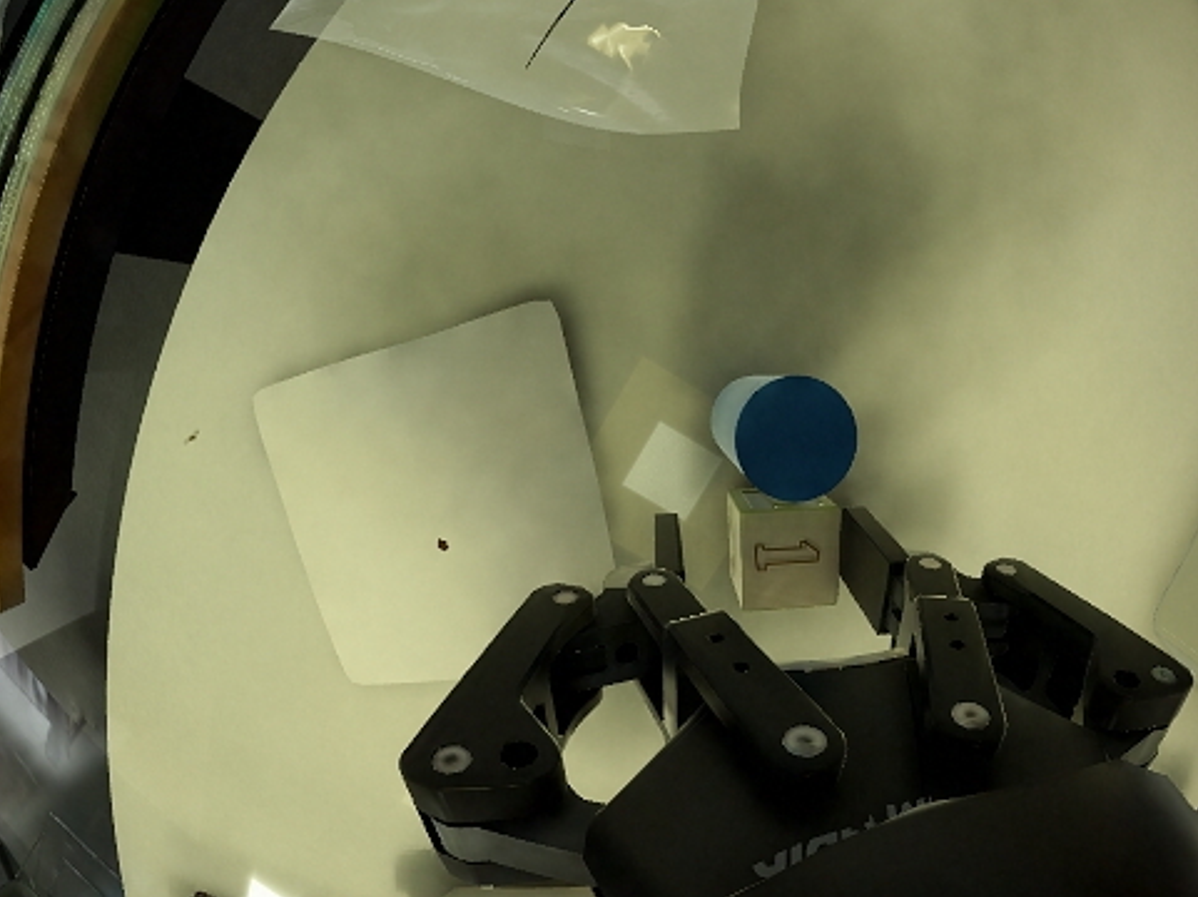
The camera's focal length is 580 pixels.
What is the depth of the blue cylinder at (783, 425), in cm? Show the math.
Real size ≈ 2.8 cm
Endpoints: (783, 376), (783, 500)
Size in pixels = 500 - 376 = 124 px
Distance from the camera = focal length · real size / size in pixels = 580 · 2.8 / 124 = 13.1 cm
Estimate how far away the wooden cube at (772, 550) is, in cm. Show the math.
Real size ≈ 3.3 cm
Endpoints: (729, 550), (838, 550)
Size in pixels = 838 - 729 = 109 px
Distance from the camera = focal length · real size / size in pixels = 580 · 3.3 / 109 = 17.6 cm
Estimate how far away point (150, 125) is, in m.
0.217
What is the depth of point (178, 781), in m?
0.224
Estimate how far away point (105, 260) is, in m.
0.237
